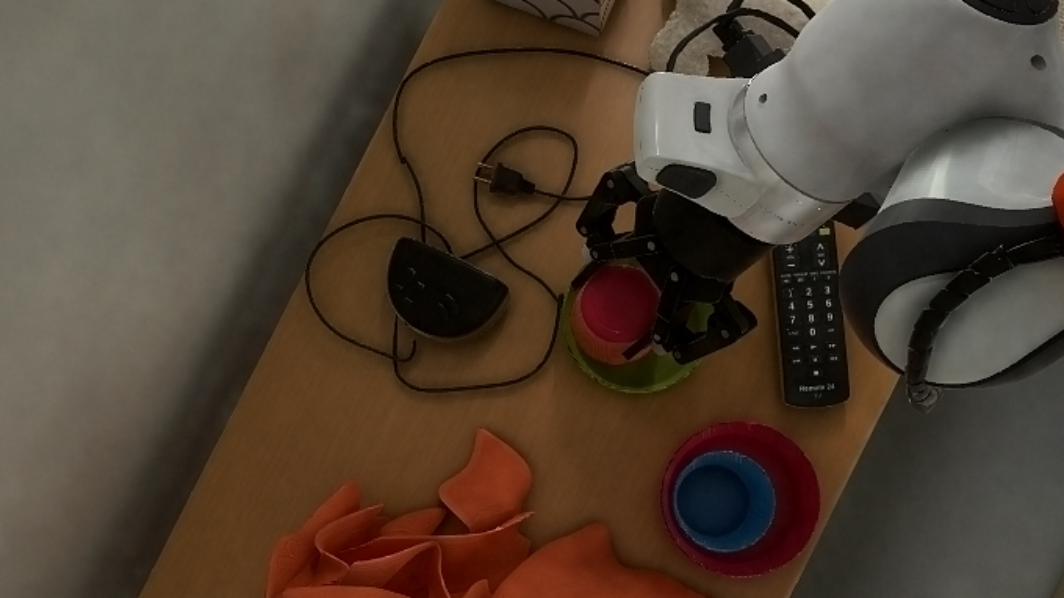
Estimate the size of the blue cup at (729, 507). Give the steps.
True size ≈ 7.4 cm
Endpoints: (687, 465), (760, 537)
Size in pixels = √((760 − 687)² + (537 − 465)²) = 103 px
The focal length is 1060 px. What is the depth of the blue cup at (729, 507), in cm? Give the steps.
Distance = focal length × true size / size in pixels = 1060 × 7.4 / 103 = 76.2 cm
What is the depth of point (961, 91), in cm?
49.6
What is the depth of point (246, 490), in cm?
90.1
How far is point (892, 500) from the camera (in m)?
1.061
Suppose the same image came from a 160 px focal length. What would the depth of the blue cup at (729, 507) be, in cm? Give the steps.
Distance = focal length × true size / size in pixels = 160 × 7.4 / 103 = 11.5 cm
